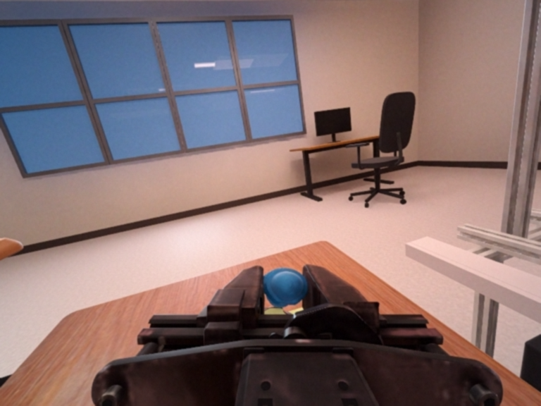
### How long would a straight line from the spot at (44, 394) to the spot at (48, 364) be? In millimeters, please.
Approx. 42 millimeters

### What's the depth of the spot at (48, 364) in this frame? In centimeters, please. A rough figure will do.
Approx. 22 centimeters

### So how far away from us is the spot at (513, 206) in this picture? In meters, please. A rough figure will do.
Approx. 0.30 meters

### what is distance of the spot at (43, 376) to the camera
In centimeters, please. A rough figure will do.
Approx. 20 centimeters

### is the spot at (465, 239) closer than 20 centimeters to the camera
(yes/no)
No

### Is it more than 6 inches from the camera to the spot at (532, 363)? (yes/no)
Yes

